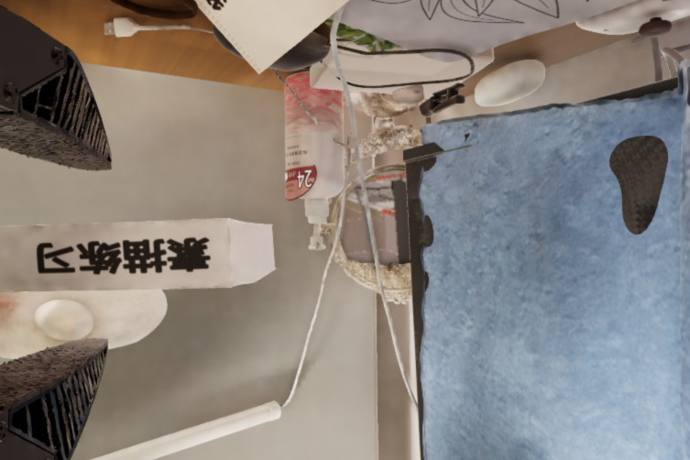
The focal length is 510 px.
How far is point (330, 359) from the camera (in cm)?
62.8
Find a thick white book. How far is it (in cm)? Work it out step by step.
Pixel: (119, 246)
Edge pixels: (63, 224), (65, 291)
Size in the image = √((65 - 63)² + (291 - 224)²) = 67 px
Real size ≈ 2.2 cm
Distance = focal length · real size / size in the image = 510 · 2.2 / 67 = 16.7 cm
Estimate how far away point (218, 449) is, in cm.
55.5
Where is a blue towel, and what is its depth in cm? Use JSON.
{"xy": [585, 374], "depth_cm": 33.3}
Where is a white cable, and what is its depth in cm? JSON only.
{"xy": [347, 96], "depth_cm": 46.7}
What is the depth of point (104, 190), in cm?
51.7
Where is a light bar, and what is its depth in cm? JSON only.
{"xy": [202, 432], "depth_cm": 52.7}
